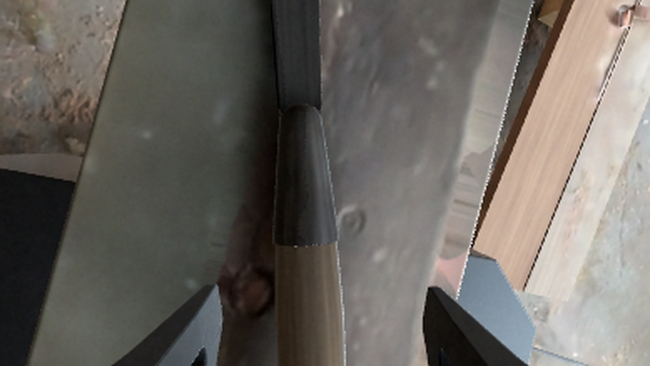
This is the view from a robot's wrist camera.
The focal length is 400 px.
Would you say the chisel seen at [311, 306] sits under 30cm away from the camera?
Yes

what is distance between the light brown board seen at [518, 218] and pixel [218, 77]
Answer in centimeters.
51.5

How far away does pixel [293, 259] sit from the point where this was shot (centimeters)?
14.8

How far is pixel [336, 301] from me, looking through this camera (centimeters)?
15.2

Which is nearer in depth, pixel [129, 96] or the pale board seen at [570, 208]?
pixel [129, 96]

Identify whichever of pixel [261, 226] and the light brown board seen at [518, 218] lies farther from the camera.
light brown board seen at [518, 218]

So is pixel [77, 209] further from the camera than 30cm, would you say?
No

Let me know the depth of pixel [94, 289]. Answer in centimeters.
15.9

